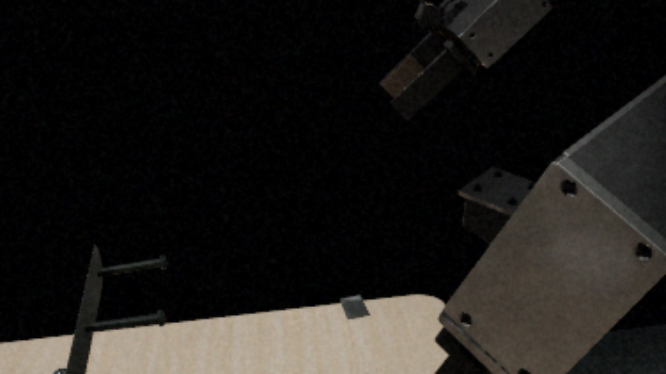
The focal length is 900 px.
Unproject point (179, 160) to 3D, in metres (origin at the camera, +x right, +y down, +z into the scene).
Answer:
(-0.310, -0.053, 1.812)

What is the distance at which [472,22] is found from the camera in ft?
2.800

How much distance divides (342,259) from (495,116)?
18.55 inches

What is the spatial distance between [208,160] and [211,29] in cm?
26.8

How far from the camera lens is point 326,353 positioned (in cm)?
81.8

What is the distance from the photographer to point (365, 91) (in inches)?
76.68

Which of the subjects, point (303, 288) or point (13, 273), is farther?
point (303, 288)

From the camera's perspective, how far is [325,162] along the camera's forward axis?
1967 mm

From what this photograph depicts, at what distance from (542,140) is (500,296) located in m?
1.797

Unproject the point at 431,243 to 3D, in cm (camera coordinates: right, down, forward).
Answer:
(22.5, 13.1, 206.5)

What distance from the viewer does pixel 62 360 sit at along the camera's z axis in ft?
2.787

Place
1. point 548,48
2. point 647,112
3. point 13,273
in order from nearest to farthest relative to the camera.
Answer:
point 647,112 → point 13,273 → point 548,48

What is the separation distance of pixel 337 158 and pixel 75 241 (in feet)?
1.913

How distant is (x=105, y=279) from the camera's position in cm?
179.6

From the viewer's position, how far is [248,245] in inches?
76.49

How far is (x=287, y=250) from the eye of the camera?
198.6cm

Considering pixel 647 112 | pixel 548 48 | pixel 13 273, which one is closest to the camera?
pixel 647 112

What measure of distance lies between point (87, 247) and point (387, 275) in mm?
687

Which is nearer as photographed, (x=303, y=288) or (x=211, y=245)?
(x=211, y=245)

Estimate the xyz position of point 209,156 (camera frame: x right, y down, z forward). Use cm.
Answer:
(-25.6, -6.2, 186.4)

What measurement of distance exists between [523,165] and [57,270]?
1043mm

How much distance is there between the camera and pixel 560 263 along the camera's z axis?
0.271 metres
